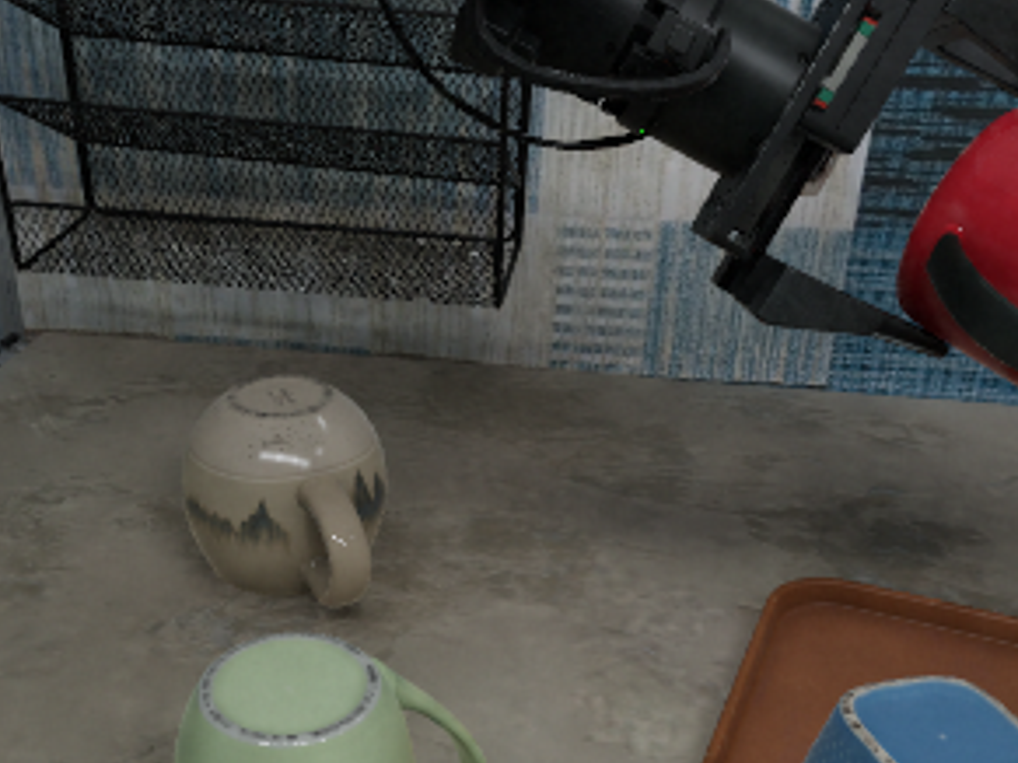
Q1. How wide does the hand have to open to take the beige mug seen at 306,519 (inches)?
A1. Something like 3.9 in.

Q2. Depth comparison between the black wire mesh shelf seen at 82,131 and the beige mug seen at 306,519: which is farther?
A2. It would be the black wire mesh shelf.

